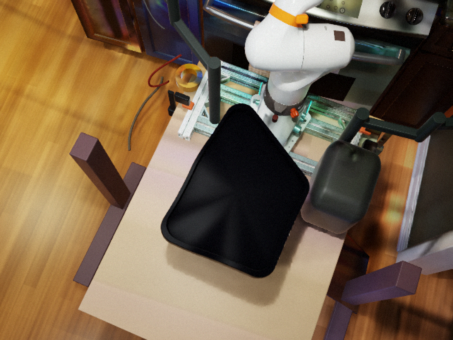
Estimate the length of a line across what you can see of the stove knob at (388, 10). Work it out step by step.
Real size ≈ 5.2 cm
Edges: (379, 10), (397, 10)
Size in the image = 397 − 379 = 18 px
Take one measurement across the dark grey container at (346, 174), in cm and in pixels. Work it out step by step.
Real size ≈ 24.6 cm
Edges: (326, 229), (357, 145)
Size in the image = √((357 − 326)² + (229 − 145)²) = 90 px
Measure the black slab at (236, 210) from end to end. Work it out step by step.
Real size ≈ 34.3 cm
Edges: (210, 259), (276, 138)
Size in the image = √((276 − 210)² + (259 − 138)²) = 138 px
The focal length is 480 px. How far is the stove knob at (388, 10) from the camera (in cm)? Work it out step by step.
Depth = focal length × real size ÷ size in the image = 480 × 5.2 ÷ 18 = 138.7 cm
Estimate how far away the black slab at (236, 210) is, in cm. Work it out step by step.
Depth = focal length × real size ÷ size in the image = 480 × 34.3 ÷ 138 = 119.3 cm
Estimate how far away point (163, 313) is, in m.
1.302
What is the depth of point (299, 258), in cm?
135.7
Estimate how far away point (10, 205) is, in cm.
218.3
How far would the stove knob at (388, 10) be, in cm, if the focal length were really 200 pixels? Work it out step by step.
Depth = focal length × real size ÷ size in the image = 200 × 5.2 ÷ 18 = 57.8 cm
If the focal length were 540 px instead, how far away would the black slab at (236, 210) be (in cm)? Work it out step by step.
Depth = focal length × real size ÷ size in the image = 540 × 34.3 ÷ 138 = 134.2 cm
